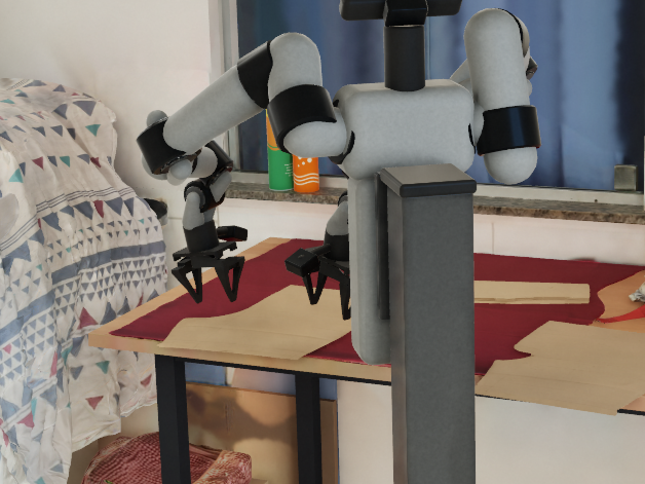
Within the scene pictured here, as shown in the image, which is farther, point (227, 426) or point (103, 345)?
point (227, 426)

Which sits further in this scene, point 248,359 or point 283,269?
point 283,269

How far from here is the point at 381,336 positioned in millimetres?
2452

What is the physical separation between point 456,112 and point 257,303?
0.794 meters

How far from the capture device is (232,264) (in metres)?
2.893

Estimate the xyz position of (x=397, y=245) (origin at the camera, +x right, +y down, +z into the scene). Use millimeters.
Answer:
(106, 4, 2316)

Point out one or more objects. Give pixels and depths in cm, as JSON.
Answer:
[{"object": "red strip", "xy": [644, 308], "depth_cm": 293.2}]

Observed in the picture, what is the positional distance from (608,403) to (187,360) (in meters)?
0.834

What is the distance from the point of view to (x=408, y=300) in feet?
7.554

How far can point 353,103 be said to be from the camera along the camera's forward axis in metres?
2.376

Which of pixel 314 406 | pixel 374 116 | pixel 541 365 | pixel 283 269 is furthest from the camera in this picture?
pixel 314 406

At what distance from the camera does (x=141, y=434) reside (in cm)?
381.3

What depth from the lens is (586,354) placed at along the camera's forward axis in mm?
2712

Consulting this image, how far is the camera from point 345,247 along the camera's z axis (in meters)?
2.750

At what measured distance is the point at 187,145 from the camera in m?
2.528

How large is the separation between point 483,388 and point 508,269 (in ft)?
2.368

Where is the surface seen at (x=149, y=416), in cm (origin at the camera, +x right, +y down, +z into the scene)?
(-39.8, 40.2, 379.4)

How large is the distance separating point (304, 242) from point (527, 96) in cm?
116.4
